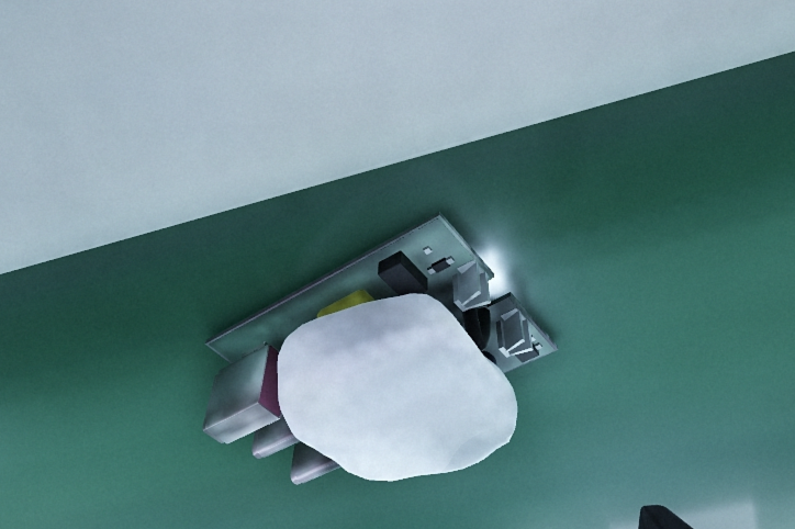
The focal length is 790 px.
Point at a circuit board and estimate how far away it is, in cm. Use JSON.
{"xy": [401, 311], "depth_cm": 11.6}
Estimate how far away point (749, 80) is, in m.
0.11
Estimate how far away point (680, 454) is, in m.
0.17
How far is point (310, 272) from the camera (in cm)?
12.9
